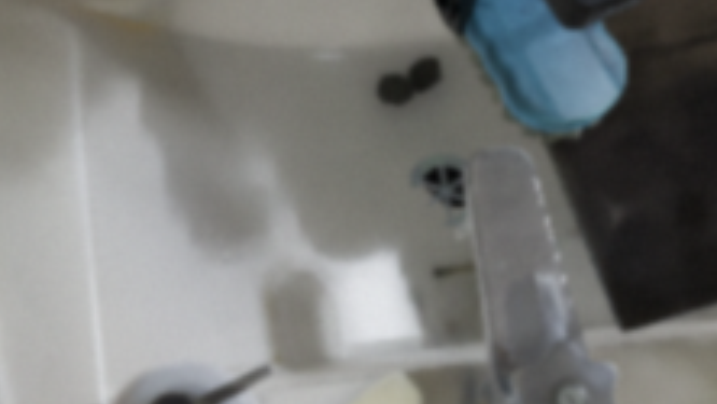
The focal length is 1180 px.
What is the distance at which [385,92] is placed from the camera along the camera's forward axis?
0.71 meters

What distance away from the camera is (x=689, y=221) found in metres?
0.61

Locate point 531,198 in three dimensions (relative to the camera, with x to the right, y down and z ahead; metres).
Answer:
(0.080, -0.002, 0.562)

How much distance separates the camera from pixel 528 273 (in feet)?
1.82

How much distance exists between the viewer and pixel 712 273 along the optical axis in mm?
606

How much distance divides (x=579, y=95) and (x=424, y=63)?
0.17 meters

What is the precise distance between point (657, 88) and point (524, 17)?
0.10 m

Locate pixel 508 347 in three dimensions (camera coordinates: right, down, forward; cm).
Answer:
(6.7, 6.5, 54.5)

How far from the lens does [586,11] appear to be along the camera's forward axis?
48.0 centimetres

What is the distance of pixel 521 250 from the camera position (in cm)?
55.6

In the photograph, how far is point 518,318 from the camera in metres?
0.55

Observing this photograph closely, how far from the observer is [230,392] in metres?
0.43

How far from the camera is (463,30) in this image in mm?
591

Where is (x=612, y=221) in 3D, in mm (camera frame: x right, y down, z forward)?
(127, 9, 609)
